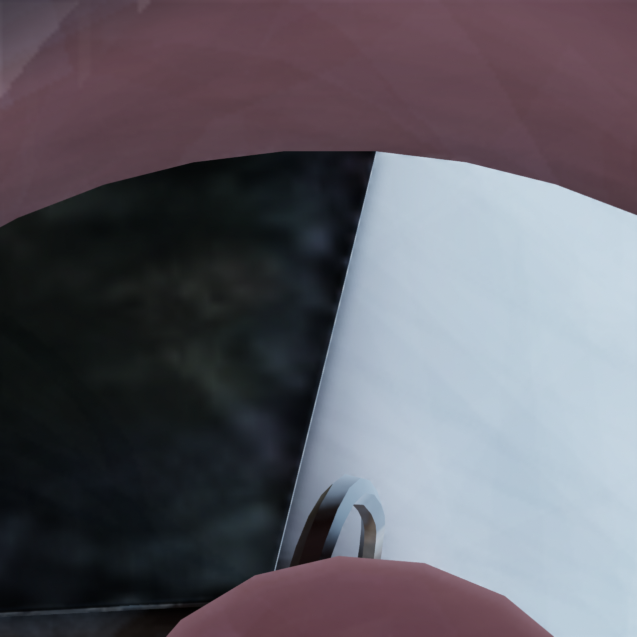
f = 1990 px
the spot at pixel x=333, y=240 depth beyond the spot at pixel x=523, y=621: 292 mm
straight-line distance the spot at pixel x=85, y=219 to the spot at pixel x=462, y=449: 103 mm
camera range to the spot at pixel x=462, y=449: 461 mm
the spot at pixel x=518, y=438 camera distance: 462 mm
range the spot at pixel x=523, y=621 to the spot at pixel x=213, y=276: 294 mm
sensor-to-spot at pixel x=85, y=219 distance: 468 mm
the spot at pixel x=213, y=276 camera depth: 464 mm
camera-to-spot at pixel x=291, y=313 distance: 462 mm
